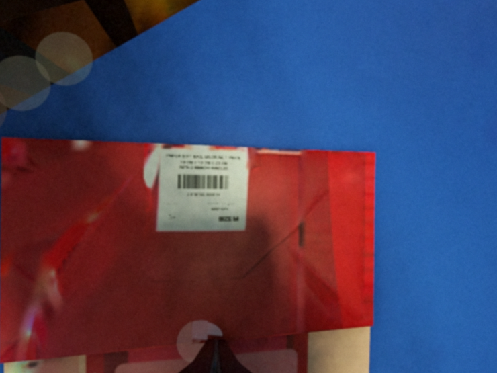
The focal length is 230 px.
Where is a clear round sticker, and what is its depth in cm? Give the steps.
Pixel: (202, 325)
Edge pixels: (178, 352), (211, 323)
Span in the image = sqrt((211 - 178)^2 + (352 - 323)^2) = 44 px
Physical span ≈ 2.2 cm
Depth = focal length * physical span / span in the image = 230 * 2.2 / 44 = 11.5 cm
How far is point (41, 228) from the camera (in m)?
0.111
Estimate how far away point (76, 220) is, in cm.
11.4
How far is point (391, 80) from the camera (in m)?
0.138
